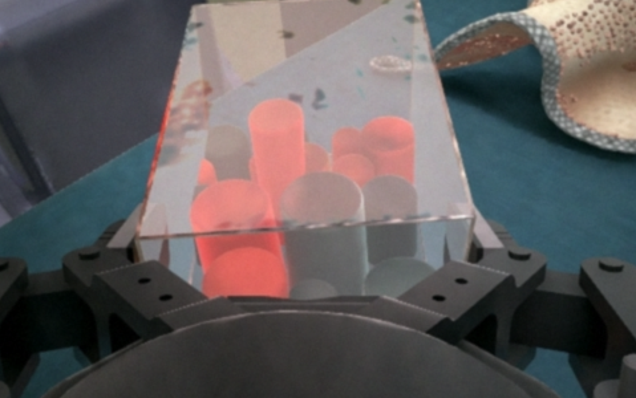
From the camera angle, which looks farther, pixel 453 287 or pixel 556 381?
pixel 556 381

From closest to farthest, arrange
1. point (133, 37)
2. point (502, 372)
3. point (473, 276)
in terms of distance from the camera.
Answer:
1. point (502, 372)
2. point (473, 276)
3. point (133, 37)

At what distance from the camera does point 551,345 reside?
14.5 centimetres

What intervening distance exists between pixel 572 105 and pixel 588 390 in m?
0.23

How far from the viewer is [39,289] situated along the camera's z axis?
141 millimetres

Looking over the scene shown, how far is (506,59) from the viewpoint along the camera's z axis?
0.40m

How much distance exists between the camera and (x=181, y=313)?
10.5 centimetres

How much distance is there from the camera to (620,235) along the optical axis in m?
0.29

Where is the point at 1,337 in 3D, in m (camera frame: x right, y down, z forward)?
(-0.068, 0.030, 0.139)

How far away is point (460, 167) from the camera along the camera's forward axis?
0.16 m

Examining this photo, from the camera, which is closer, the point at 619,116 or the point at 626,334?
the point at 626,334

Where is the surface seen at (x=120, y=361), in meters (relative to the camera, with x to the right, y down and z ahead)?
(-0.021, 0.017, 0.067)

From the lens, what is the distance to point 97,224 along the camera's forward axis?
324 millimetres

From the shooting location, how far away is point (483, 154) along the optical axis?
13.38 inches

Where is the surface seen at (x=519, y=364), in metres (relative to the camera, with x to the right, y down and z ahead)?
(0.044, 0.036, 0.142)

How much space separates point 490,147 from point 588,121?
1.96 inches

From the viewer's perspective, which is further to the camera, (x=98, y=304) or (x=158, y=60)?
(x=158, y=60)

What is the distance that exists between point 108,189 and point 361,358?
0.30 m

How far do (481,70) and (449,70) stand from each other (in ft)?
0.06

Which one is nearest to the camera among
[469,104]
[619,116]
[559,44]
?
[559,44]

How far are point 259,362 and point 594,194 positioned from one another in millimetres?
291

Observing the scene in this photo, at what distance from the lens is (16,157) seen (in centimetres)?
49.6
